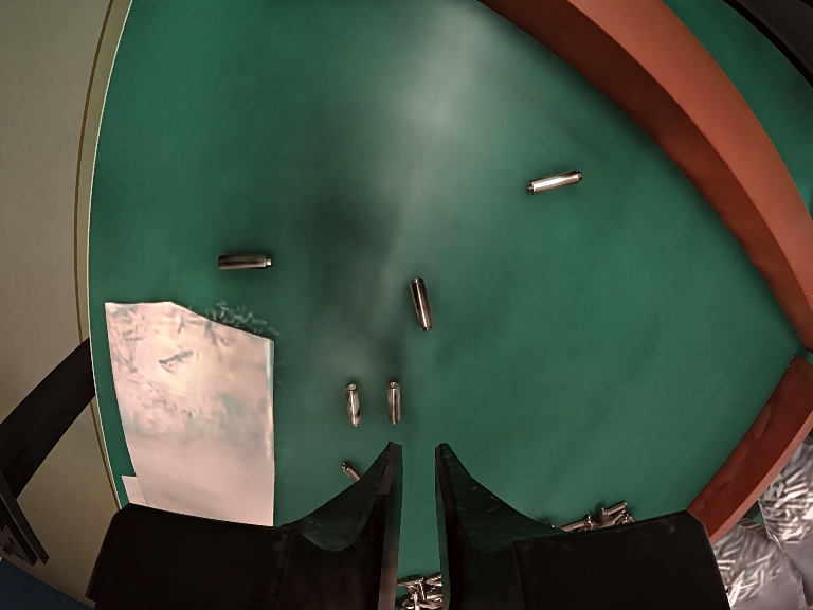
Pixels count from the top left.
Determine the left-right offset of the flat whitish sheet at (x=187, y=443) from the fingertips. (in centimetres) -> 11.6 centimetres to the left
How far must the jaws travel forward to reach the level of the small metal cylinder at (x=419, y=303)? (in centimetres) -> 4.1 centimetres
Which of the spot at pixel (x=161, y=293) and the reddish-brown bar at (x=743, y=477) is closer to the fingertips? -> The spot at pixel (x=161, y=293)
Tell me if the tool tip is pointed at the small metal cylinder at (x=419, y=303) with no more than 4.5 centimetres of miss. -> Yes
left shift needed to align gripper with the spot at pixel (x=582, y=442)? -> No
